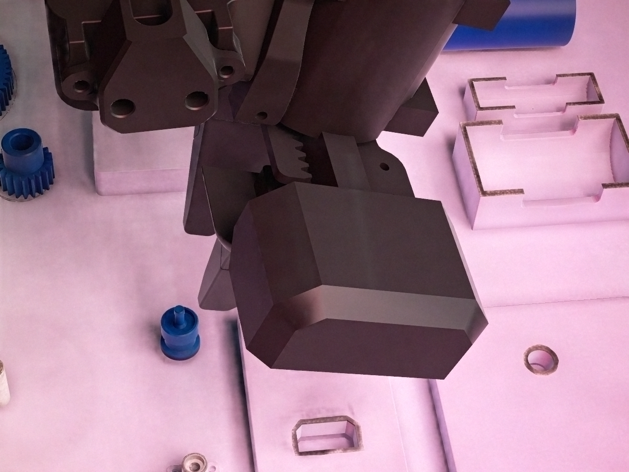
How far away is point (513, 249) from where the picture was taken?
20.19 inches

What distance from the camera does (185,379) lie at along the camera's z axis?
0.466 m

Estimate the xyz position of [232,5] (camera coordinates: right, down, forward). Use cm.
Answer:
(-2.0, -5.7, 33.1)

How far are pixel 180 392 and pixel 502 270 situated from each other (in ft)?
0.436

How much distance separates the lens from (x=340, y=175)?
13.95 inches

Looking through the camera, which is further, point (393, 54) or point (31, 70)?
point (31, 70)

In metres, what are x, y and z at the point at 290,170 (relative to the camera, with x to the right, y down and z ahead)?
(-0.006, -0.018, 0.358)

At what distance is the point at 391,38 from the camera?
1.119 feet

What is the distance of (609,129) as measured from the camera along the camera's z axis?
53.8 cm

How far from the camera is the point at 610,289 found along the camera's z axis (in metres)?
0.503

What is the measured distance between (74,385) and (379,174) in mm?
151

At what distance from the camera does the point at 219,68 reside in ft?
1.080

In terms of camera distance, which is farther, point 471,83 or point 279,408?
point 471,83

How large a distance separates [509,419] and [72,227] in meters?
0.180

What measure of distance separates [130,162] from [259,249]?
0.193 meters

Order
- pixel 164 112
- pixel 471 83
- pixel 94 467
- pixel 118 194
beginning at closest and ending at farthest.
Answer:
pixel 164 112 < pixel 94 467 < pixel 118 194 < pixel 471 83

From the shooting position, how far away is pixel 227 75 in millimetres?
332
